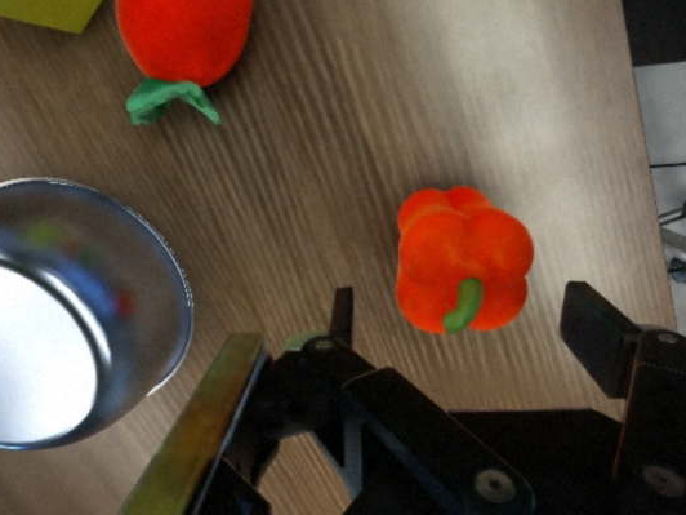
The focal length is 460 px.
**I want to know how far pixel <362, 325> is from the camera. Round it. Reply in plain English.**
Pixel <362, 325> sits 22 centimeters from the camera.

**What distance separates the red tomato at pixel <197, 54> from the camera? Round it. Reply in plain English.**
The red tomato at pixel <197, 54> appears at a camera distance of 14 centimeters.

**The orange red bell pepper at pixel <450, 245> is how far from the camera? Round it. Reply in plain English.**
The orange red bell pepper at pixel <450, 245> lies at roughly 14 centimeters from the camera.

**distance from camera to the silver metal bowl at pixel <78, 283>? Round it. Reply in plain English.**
The silver metal bowl at pixel <78, 283> has a depth from the camera of 17 centimeters.

